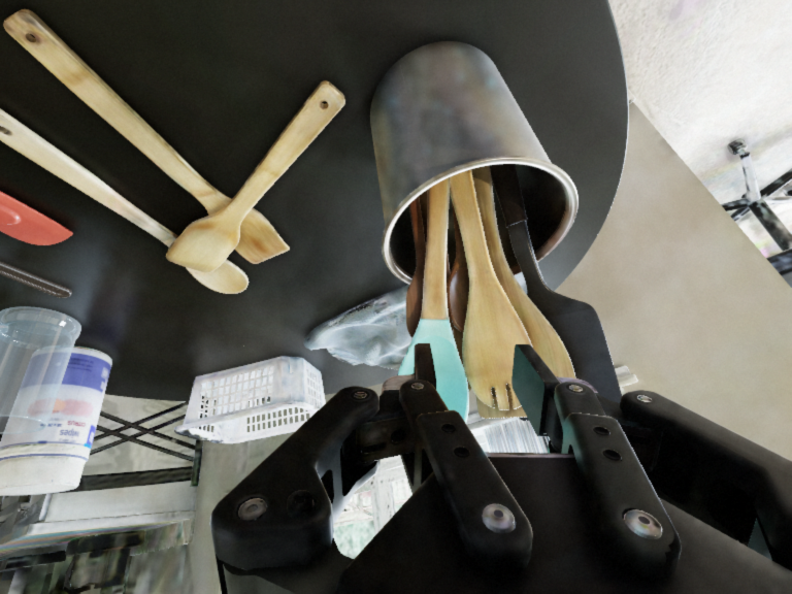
<question>Tell me the sideways distance I'd have to cover to line up with the wooden spatula at (94,97).</question>
<answer>Left: 0.279 m.</answer>
<question>How far ahead, along the approach direction, is the silver metal container at (434,118) from the gripper fingers?</question>
<answer>0.125 m.</answer>
<question>What's the hand-relative offset to the wooden spoon at (12,135)?</question>
<answer>Left: 0.359 m / up: 0.120 m / forward: 0.172 m.</answer>
<question>How far forward must the end effector still travel before its fingertips draw even with the wooden fork spoon at (490,347)?</question>
<answer>0.129 m.</answer>
<question>Distance from the jaw tips to the spot at pixel (448,383) along the approach axis?</question>
<answer>0.112 m.</answer>
<question>Gripper fingertips — closer to the spot at pixel (260,137) or the spot at pixel (145,213)?</question>
<answer>The spot at pixel (260,137).</answer>
